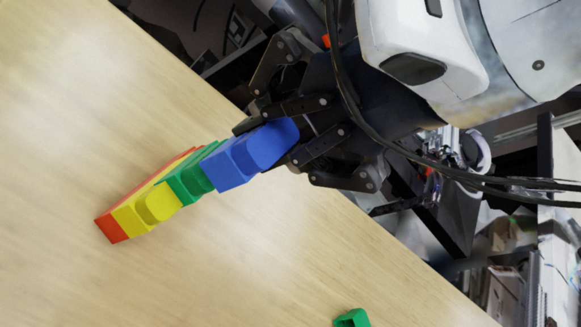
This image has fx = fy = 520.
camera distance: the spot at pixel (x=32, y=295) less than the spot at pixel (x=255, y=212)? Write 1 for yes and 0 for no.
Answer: 1
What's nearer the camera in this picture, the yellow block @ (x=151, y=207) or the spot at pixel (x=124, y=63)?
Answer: The yellow block @ (x=151, y=207).
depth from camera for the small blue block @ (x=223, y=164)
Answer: Approx. 408 mm.
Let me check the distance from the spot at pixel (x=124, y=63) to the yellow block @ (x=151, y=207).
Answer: Approx. 211 mm.
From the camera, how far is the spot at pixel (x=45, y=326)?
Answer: Approx. 458 mm.
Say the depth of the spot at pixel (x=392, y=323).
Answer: Approx. 785 mm.
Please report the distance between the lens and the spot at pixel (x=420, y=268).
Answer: Approx. 873 mm.
